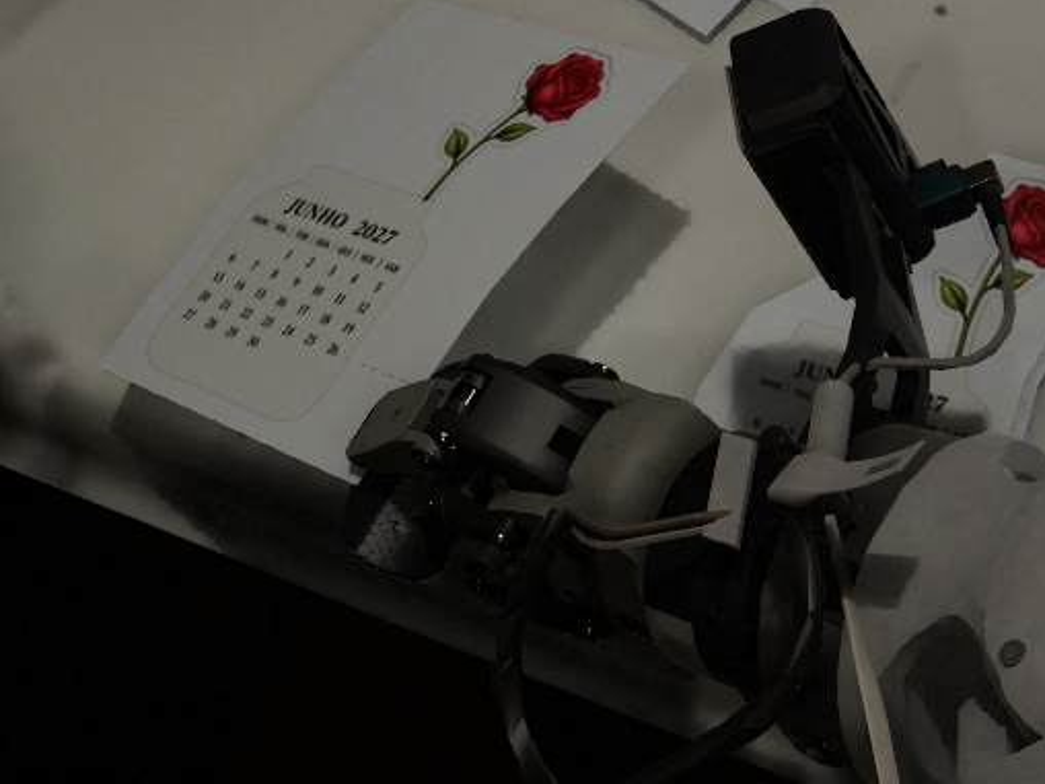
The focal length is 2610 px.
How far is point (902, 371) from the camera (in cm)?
59.5
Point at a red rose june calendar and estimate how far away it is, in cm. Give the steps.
Location: (356, 194)
Opposite edges: (224, 425), (541, 26)
Apparent span = sqrt((541 - 224)^2 + (425 - 26)^2) = 510 px
Real span ≈ 14.9 cm
Distance from the camera = focal length * real span / apparent span = 2610 * 14.9 / 510 = 76.3 cm
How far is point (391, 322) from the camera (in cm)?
68.8
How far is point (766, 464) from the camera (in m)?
0.52
